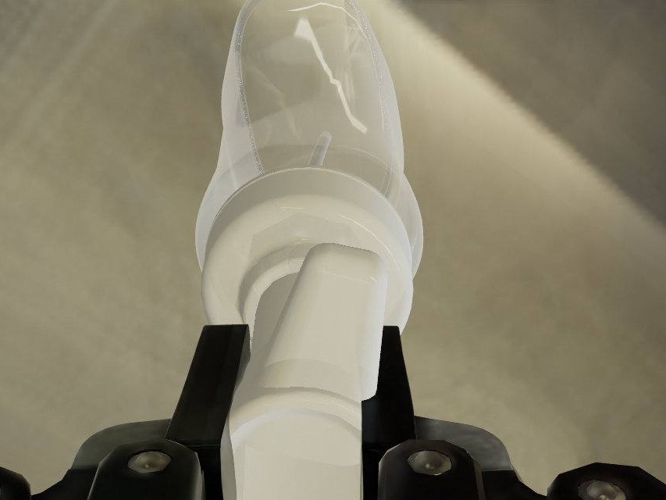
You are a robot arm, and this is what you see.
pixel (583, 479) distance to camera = 0.104 meters
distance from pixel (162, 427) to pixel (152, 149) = 0.236 meters
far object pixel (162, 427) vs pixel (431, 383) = pixel (431, 383)
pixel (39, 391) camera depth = 0.392 meters
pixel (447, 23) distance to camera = 0.332 meters
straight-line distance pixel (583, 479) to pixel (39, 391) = 0.327 meters
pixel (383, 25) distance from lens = 0.332 meters
